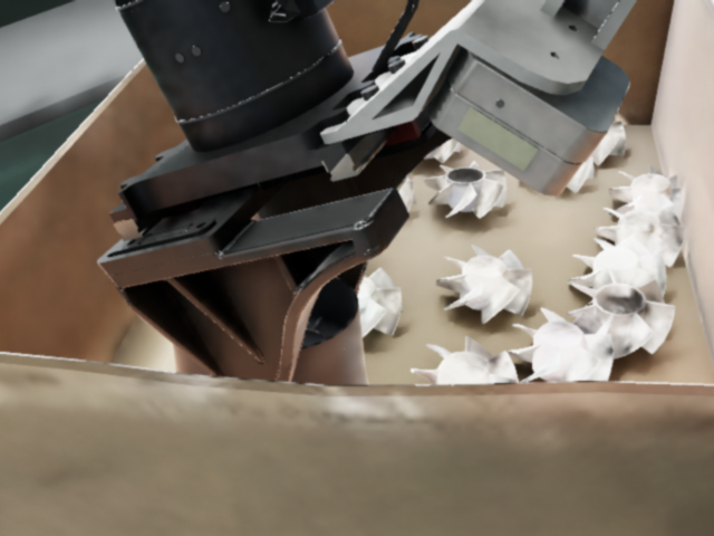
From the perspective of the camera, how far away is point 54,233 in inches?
14.94

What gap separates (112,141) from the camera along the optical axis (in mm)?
429

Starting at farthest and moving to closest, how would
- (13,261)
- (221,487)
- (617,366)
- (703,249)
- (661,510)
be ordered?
(703,249), (617,366), (13,261), (221,487), (661,510)

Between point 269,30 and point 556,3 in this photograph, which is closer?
point 556,3

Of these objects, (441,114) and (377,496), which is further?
(377,496)

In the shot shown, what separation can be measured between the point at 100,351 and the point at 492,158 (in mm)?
252

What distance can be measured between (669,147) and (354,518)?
0.35 meters

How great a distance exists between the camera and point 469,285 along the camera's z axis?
0.44 metres

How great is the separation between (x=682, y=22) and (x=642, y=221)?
0.15 m

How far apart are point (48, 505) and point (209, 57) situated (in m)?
0.16

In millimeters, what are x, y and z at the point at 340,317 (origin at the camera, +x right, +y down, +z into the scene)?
(-6, 20, 361)

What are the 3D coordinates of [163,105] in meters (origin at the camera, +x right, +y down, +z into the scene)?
(-0.102, -0.086, 0.485)

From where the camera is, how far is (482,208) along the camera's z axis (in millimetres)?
507

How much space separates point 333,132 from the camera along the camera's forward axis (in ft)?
0.80

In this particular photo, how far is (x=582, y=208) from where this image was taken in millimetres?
516

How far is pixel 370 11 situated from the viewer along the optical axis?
60.9 centimetres

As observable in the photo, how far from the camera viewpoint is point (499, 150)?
231 millimetres
